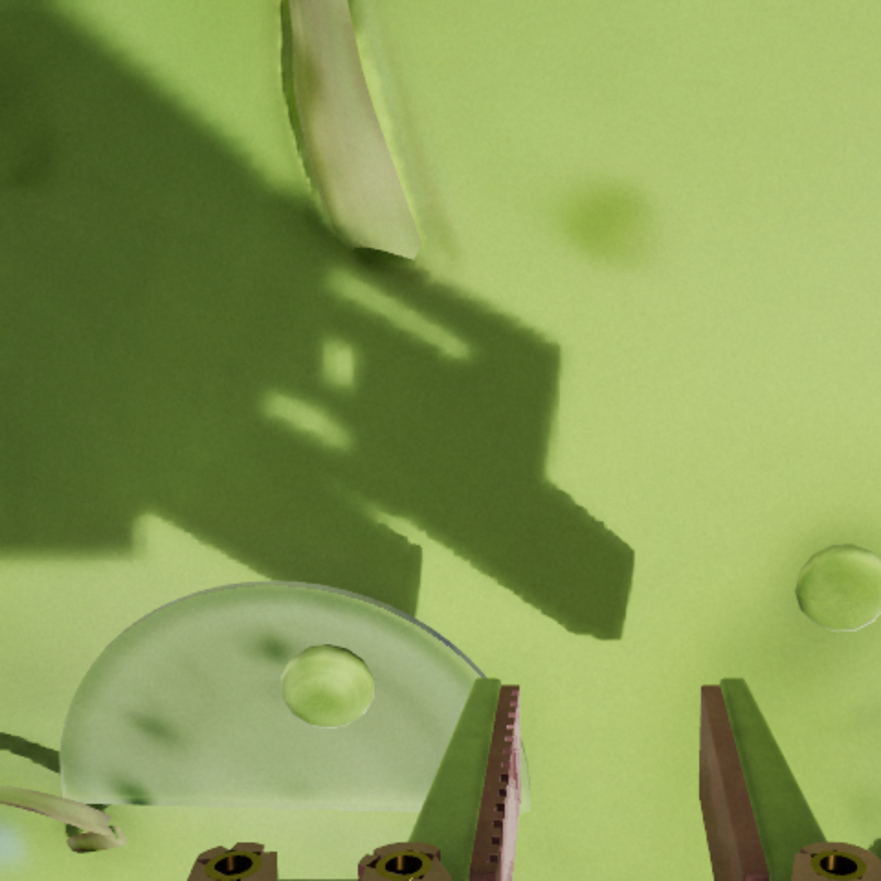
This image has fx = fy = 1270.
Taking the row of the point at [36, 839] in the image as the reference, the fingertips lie above it.
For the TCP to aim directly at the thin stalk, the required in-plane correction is 10.8 cm left and 2.1 cm down.
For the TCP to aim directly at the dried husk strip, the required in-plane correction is 4.0 cm left and 9.8 cm up.
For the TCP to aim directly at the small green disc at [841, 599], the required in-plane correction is 4.0 cm right and 1.7 cm up.
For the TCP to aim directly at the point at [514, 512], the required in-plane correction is 1.6 cm left and 3.1 cm up.
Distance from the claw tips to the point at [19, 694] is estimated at 11.5 cm.
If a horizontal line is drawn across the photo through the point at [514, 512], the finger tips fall below it.
